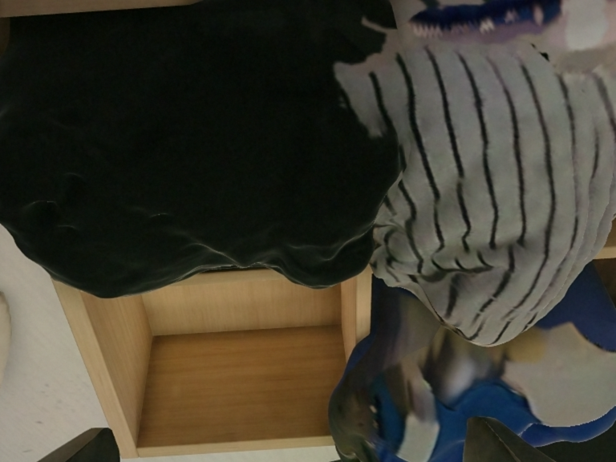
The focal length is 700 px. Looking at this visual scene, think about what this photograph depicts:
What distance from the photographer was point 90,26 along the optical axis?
0.14 metres

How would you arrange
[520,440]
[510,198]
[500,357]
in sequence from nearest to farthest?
[520,440] → [510,198] → [500,357]

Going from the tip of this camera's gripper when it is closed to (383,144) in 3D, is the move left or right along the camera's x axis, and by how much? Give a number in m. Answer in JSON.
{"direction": "right", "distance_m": 0.018}

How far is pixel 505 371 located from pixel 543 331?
0.048ft

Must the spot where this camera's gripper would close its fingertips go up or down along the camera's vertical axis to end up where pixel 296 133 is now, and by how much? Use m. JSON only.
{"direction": "up", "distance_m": 0.054}

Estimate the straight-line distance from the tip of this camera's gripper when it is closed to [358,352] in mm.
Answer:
65

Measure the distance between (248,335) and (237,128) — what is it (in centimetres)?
15.1

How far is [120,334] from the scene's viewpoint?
0.22 metres

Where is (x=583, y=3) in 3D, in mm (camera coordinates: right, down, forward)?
(51, -42, 129)

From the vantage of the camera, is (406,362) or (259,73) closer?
(259,73)

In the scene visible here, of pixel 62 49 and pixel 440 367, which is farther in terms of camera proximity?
pixel 440 367

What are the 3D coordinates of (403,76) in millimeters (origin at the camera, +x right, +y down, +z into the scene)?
(17, -28, 126)

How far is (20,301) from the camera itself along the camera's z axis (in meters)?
0.26

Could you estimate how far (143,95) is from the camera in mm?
130

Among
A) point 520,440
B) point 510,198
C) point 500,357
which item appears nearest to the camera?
point 520,440

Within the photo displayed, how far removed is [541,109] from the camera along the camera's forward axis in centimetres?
13.7

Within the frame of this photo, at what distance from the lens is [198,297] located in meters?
0.25

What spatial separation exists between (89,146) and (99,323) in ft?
0.29

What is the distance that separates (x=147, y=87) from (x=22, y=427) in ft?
0.77

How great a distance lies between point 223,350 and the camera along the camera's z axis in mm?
260

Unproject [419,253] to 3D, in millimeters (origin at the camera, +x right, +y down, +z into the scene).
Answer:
(26, 5, 161)

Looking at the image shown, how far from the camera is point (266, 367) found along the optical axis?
0.25 meters

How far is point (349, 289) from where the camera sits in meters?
0.21

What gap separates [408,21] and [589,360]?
0.11 meters

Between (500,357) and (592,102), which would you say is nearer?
(592,102)

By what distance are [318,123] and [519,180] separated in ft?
0.15

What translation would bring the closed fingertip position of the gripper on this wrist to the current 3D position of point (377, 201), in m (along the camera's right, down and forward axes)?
(0.017, -0.042, 0.002)
